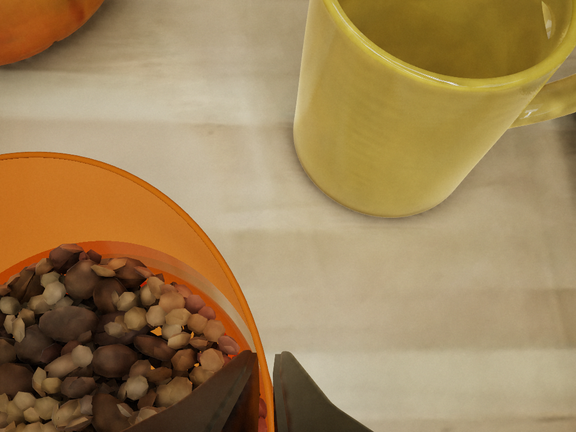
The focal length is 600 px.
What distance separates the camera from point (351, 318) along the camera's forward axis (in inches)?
9.59

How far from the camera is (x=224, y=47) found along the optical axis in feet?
0.963

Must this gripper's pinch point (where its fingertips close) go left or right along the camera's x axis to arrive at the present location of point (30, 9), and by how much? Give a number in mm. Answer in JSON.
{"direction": "left", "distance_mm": 97}

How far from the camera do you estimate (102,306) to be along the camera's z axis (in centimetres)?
14.4

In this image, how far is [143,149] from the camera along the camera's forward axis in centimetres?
26.6

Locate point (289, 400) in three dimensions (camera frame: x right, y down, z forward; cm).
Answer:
(0.0, 2.1, 6.9)

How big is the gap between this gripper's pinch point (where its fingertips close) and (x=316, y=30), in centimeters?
12.4

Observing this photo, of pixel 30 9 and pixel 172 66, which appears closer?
pixel 30 9

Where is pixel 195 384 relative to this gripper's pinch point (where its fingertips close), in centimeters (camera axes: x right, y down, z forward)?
(-1.7, 1.0, 2.7)

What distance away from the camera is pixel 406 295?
0.820ft

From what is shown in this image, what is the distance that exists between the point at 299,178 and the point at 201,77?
0.070 metres

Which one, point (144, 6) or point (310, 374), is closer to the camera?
point (310, 374)

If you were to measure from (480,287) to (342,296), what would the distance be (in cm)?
6.0

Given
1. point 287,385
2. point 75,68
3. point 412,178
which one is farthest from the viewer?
point 75,68

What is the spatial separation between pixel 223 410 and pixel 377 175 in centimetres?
16.9

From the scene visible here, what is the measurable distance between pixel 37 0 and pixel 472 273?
8.24 inches

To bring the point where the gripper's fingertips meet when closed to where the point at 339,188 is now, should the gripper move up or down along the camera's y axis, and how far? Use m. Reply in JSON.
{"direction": "up", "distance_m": 0.039}

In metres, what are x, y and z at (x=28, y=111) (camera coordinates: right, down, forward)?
(-0.117, -0.047, 0.269)

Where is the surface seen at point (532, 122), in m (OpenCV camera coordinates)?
(0.101, -0.039, 0.247)

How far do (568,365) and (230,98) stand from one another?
0.188 meters

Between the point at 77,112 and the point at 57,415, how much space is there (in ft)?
0.577

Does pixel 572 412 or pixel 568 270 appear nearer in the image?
pixel 572 412

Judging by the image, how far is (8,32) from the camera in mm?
236

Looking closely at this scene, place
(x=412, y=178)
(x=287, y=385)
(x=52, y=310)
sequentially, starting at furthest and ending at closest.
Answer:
1. (x=412, y=178)
2. (x=52, y=310)
3. (x=287, y=385)

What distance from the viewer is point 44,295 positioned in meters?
0.142

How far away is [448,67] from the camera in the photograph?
10.60 inches

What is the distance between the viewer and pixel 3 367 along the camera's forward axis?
136mm
